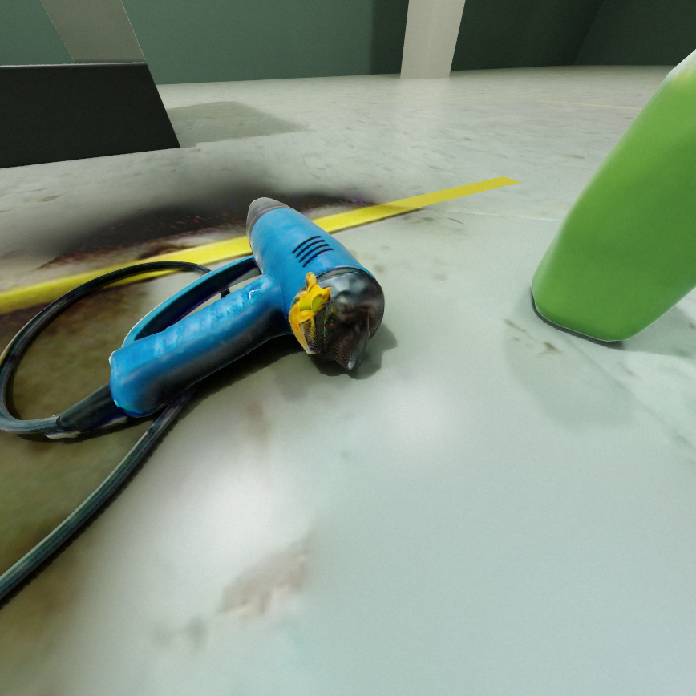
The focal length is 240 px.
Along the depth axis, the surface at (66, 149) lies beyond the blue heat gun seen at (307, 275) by 45.4 cm.
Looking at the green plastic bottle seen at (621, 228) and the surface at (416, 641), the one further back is the green plastic bottle seen at (621, 228).
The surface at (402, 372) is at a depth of 19.1 cm.
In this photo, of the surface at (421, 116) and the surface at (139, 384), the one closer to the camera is the surface at (139, 384).
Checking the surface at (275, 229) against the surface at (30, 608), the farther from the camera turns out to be the surface at (275, 229).
